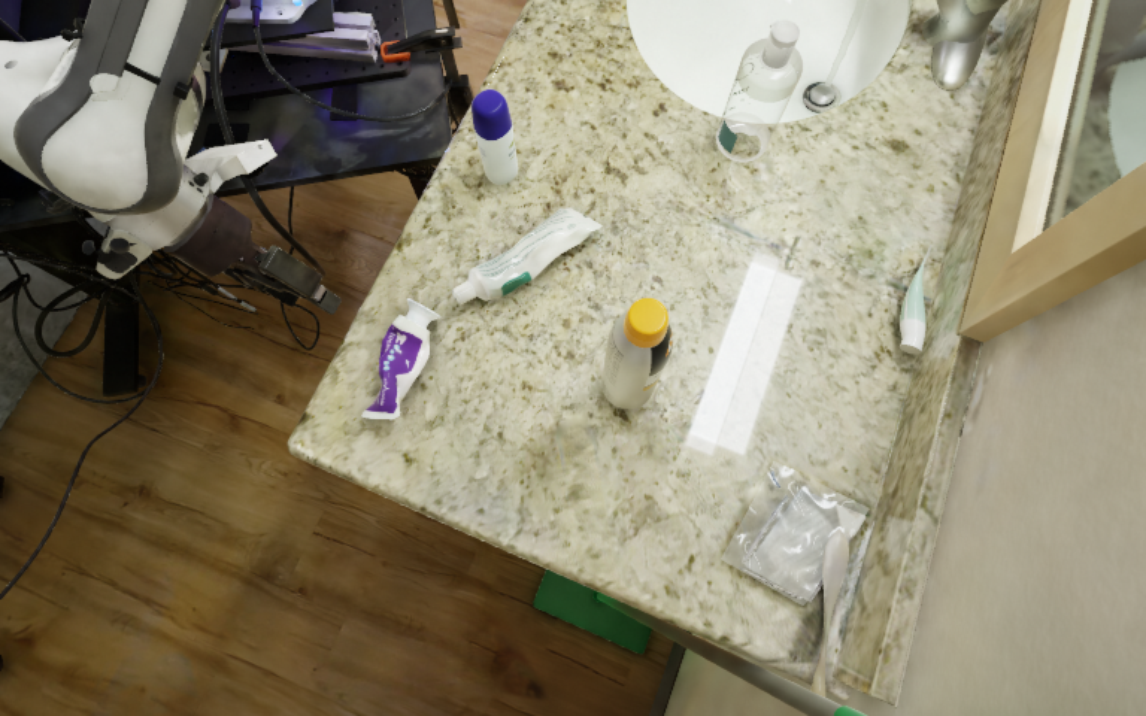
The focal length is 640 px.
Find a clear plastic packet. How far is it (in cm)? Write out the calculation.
Pixel: (784, 503)
Endpoints: (767, 586), (822, 484)
Apparent span = √((822 − 767)² + (586 − 484)²) = 116 px
Physical span ≈ 10.8 cm
Depth = focal length × physical span / apparent span = 640 × 10.8 / 116 = 59.6 cm
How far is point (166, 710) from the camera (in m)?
1.296
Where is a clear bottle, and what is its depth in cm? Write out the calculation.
Pixel: (752, 99)
Endpoints: (730, 92), (784, 111)
Apparent span = √((784 − 730)² + (111 − 92)²) = 57 px
Physical span ≈ 5.7 cm
Depth = focal length × physical span / apparent span = 640 × 5.7 / 57 = 64.0 cm
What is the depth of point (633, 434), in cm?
62.2
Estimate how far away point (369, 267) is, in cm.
158.4
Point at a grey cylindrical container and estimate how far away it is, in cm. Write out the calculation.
Pixel: (636, 382)
Endpoints: (605, 355), (663, 371)
Apparent span = √((663 − 605)² + (371 − 355)²) = 60 px
Physical span ≈ 4.9 cm
Depth = focal length × physical span / apparent span = 640 × 4.9 / 60 = 52.3 cm
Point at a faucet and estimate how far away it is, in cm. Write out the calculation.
Pixel: (955, 24)
Endpoints: (922, 27), (981, 51)
Apparent span = √((981 − 922)² + (51 − 27)²) = 64 px
Physical span ≈ 7.3 cm
Depth = focal length × physical span / apparent span = 640 × 7.3 / 64 = 73.0 cm
